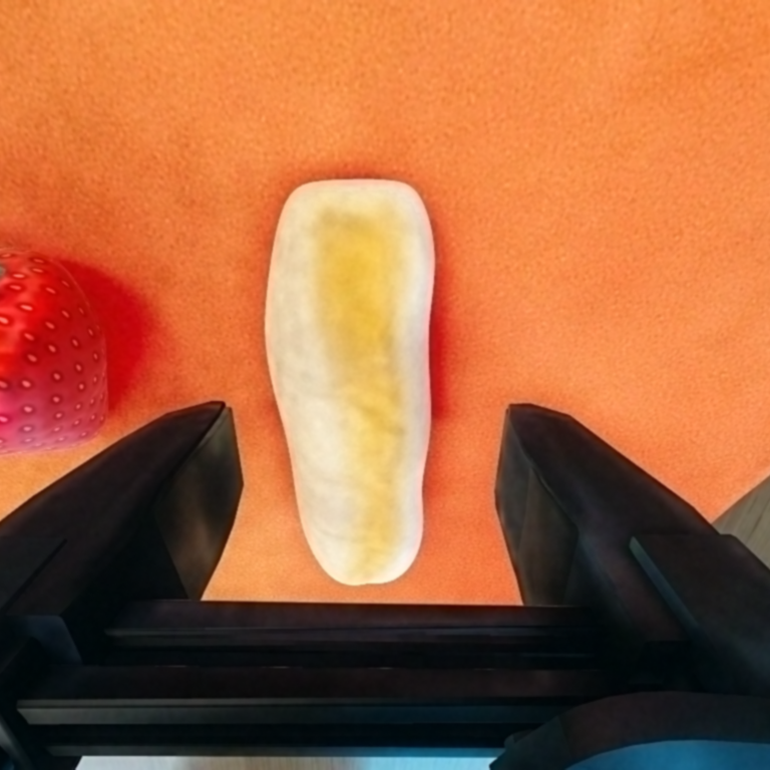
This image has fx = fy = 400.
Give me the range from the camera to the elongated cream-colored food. 8.3 centimeters
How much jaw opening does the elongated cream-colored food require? 3.2 centimeters
